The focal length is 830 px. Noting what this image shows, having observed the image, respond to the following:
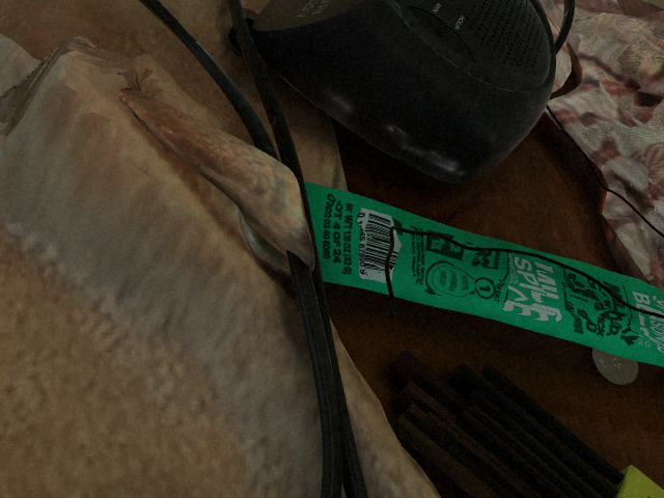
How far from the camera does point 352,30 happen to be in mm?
271

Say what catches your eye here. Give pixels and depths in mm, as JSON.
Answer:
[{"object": "black alarm clock", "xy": [431, 77], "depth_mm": 275}, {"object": "black cable", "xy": [347, 468], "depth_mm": 194}]

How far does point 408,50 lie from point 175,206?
111 millimetres

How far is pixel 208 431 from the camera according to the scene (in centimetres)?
21.1

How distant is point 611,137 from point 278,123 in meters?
0.186

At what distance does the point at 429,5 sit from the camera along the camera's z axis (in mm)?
288

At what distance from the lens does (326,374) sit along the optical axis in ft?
0.667

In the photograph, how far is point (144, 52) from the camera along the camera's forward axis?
0.245 meters

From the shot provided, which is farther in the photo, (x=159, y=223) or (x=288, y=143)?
(x=288, y=143)

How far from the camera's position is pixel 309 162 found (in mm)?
290

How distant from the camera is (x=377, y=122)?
28.4 centimetres

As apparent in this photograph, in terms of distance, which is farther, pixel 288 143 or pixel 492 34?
pixel 492 34

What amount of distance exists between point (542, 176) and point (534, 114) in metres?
0.061

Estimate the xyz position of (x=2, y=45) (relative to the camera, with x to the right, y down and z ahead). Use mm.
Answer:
(-89, -55, 224)

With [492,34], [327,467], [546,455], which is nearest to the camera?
[327,467]

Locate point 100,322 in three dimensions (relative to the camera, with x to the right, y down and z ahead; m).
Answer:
(-0.060, 0.019, 0.214)

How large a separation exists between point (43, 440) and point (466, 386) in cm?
12.9

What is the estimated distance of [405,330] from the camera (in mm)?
273
